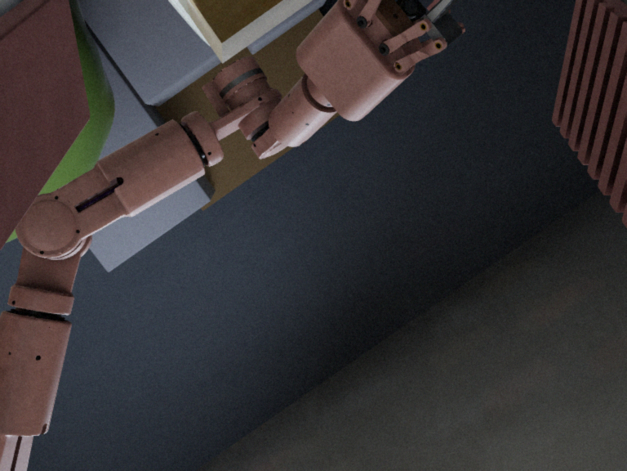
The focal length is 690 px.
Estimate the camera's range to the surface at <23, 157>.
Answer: 8.0 centimeters
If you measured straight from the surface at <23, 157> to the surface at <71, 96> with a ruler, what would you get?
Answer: 1.9 centimeters
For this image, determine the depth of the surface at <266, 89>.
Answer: 75.0 centimeters
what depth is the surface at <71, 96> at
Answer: 9.6 centimeters
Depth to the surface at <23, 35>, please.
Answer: 8.0 centimeters
